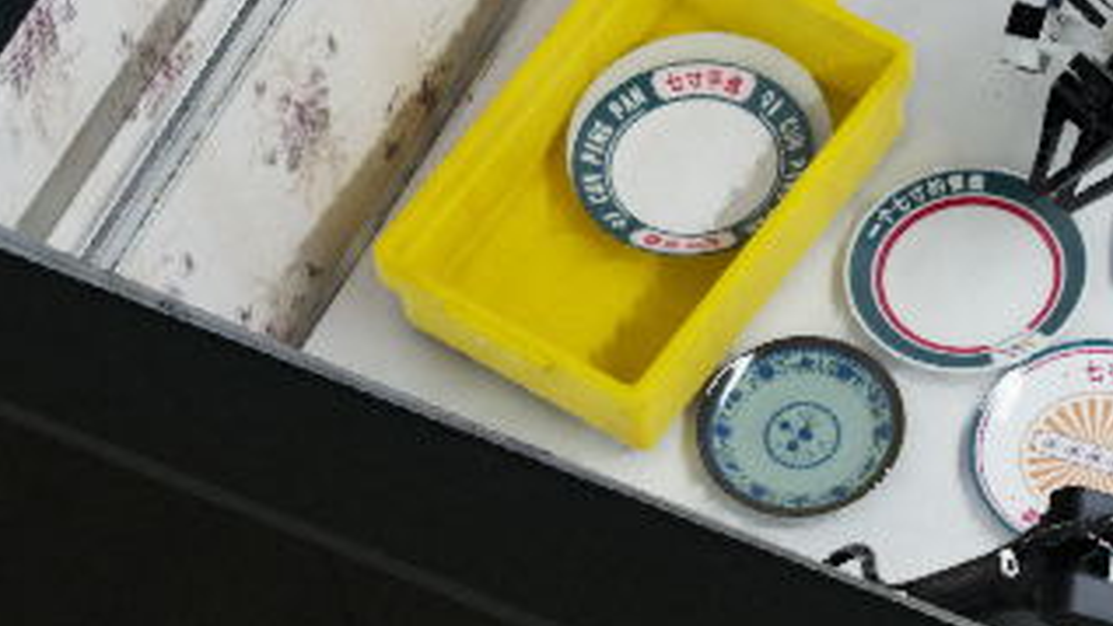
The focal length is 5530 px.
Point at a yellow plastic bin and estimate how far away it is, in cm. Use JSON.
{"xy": [509, 236], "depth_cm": 415.3}
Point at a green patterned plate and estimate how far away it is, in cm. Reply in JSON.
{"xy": [775, 442], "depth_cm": 403.8}
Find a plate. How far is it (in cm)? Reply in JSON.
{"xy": [803, 85], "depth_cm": 417.2}
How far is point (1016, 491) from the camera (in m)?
3.996
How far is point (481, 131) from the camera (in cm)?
408.7
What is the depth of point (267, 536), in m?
2.982
